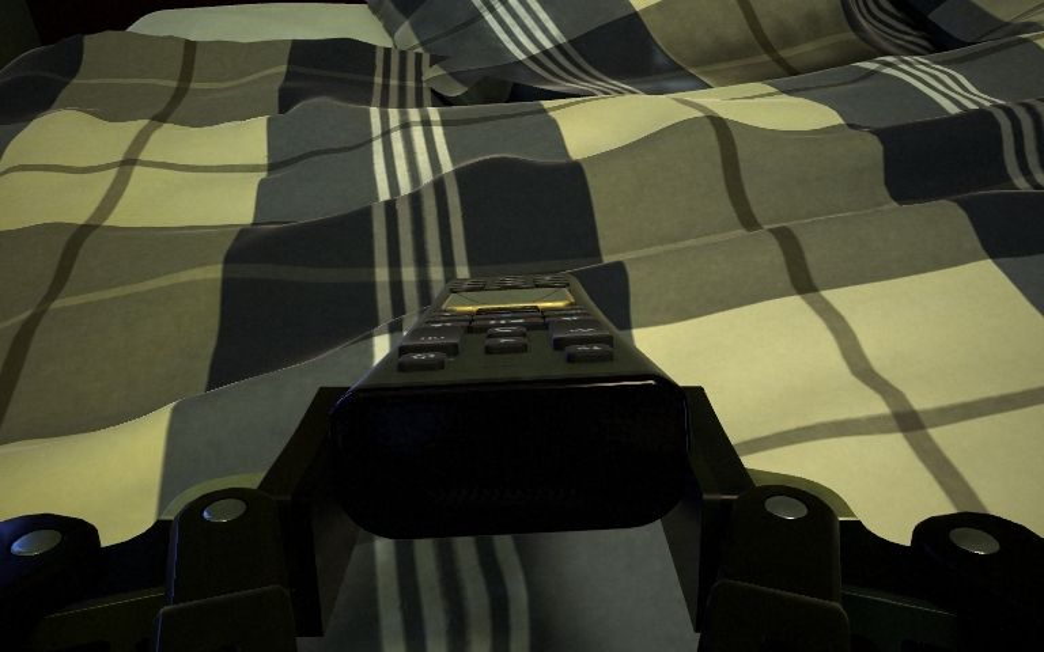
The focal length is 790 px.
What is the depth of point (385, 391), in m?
0.111
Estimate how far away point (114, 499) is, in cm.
21.9
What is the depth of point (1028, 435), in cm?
25.0
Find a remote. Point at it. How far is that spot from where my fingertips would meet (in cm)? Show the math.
Where the fingertips would meet: at (511, 432), depth ~ 14.0 cm
Remote: at (521, 379), depth ~ 11.2 cm
Ahead = object depth - fingertip depth = 11.2 - 14.0 = -2.8 cm
Right of the fingertips ~ 0.2 cm
Down from the fingertips ~ -1.1 cm
Total distance = sqrt(ahead**2 + right**2 + down**2) = sqrt((-2.8)**2 + 0.2**2 + (-1.1)**2) = 3.0 cm
